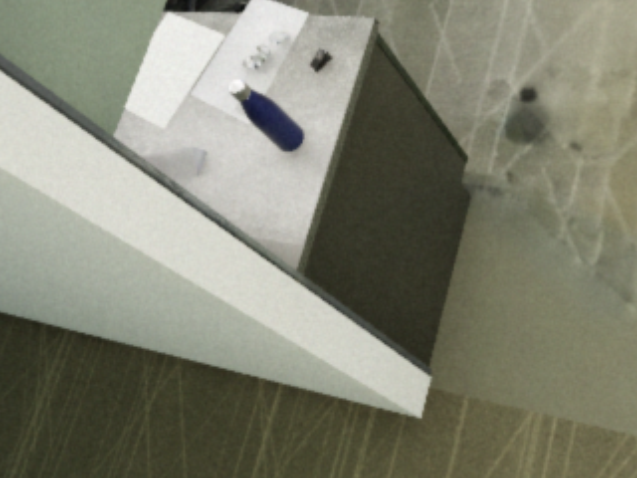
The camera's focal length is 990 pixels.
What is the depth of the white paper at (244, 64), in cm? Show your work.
Physical size ≈ 31.1 cm
Opposite edges: (220, 109), (278, 2)
Size in the image = √((278 − 220)² + (109 − 2)²) = 122 px
Depth = focal length × physical size / size in the image = 990 × 31.1 / 122 = 252.4 cm
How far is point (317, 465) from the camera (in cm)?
283.1
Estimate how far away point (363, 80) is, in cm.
232.4
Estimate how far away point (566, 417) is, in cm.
259.7
